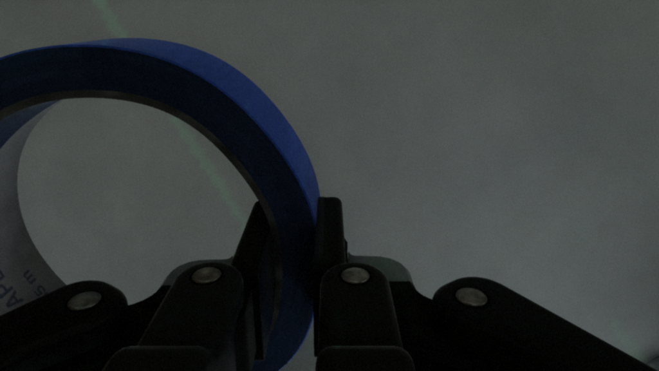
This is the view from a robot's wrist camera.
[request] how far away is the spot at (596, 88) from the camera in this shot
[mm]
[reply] 191 millimetres
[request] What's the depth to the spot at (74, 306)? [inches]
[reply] 2.7 inches
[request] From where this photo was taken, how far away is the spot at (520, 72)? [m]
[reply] 0.189 metres
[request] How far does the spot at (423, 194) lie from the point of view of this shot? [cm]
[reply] 20.9 centimetres
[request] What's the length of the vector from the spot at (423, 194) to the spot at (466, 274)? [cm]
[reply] 4.9 centimetres
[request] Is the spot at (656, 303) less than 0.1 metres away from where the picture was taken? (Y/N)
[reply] N
